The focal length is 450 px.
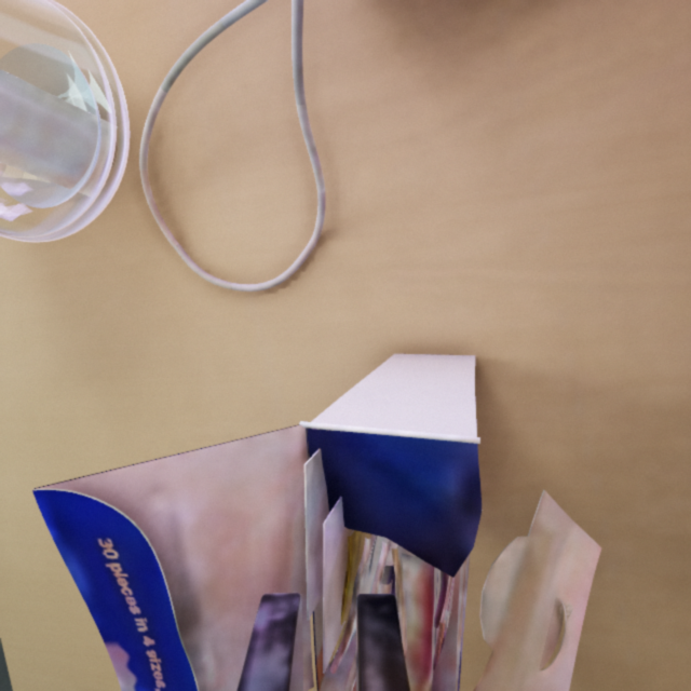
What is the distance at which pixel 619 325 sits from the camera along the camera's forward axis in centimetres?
16.8

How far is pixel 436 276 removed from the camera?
0.603 feet

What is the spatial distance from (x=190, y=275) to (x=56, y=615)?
0.236 m

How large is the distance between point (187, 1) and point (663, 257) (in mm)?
220

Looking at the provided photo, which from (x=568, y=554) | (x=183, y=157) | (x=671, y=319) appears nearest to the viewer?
(x=568, y=554)

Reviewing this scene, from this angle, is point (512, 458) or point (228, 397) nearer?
point (512, 458)

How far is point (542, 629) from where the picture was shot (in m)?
0.112

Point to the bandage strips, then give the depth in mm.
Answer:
[334,541], 96 mm

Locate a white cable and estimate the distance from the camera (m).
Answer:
(246, 9), 0.147 m

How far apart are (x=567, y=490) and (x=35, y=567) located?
0.308m

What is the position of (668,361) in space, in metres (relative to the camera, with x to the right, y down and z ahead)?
(0.119, 0.006, 0.166)

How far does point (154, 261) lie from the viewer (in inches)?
8.65

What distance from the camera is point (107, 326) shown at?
0.234 meters

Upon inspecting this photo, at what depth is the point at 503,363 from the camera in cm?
18.2

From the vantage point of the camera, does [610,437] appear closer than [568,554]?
No

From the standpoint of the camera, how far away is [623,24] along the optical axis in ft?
0.504

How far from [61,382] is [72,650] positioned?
0.566 feet

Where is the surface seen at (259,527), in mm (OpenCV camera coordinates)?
(-18, 38, 93)

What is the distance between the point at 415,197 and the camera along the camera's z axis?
18.1cm
